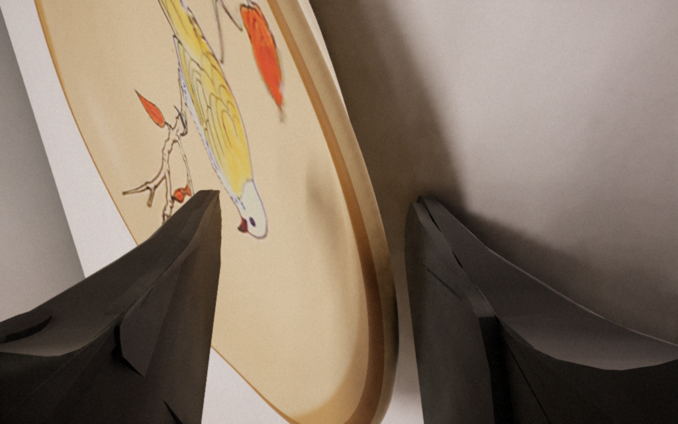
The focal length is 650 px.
> Judge whether the spot at pixel <626, 49> lies more than 55 millimetres away from the camera. Return a boolean.
true
> Next: the spot at pixel <201, 60> or the spot at pixel <133, 318>, which is closer to the camera?
the spot at pixel <133, 318>
> In three-dimensional space, how far apart are the spot at pixel <210, 293> and the spot at pixel <626, 49>?
93 millimetres
> How far away from the viewer does the spot at pixel <89, 380> sit?
71 millimetres
> How far is the spot at pixel <133, 318> from the spot at pixel <89, 380>?
14 millimetres
> Of the two, the spot at pixel <232, 91> and the spot at pixel <632, 164>, which is closest to the camera?
the spot at pixel <632, 164>
> What distance is the spot at pixel <210, 293> from the camera at?
141 millimetres
